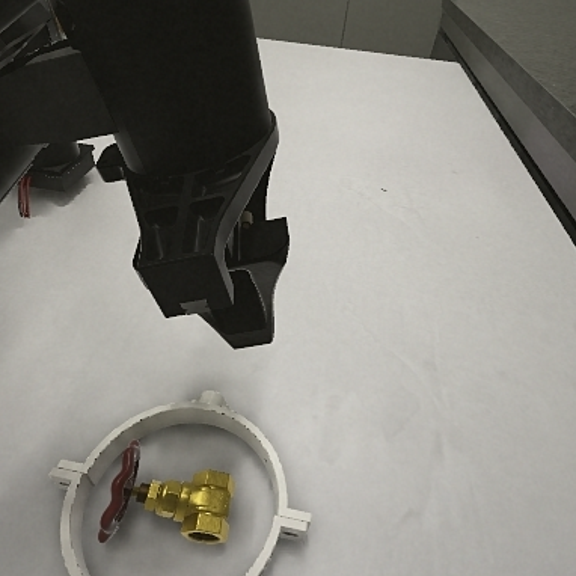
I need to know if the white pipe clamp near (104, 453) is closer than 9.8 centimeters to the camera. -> no
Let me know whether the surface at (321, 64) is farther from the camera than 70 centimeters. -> yes
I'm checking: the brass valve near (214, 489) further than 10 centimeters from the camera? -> yes
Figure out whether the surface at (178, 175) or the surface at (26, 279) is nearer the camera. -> the surface at (178, 175)
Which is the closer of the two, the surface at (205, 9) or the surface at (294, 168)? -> the surface at (205, 9)
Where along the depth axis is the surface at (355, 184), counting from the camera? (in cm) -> 54.7 centimeters
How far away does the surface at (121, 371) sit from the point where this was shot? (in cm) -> 28.3 centimeters
